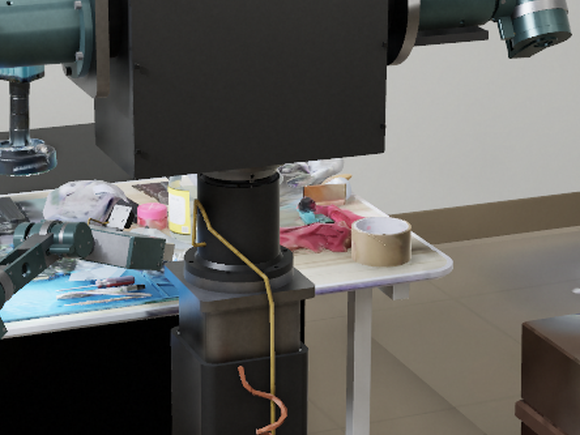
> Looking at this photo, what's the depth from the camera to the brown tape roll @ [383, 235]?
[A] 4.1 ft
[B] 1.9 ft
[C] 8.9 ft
C
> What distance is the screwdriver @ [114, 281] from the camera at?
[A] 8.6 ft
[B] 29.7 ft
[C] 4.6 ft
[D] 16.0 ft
A
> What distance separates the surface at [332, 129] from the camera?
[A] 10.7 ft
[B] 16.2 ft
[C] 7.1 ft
C
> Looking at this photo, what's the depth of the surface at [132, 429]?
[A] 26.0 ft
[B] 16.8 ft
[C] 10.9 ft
C
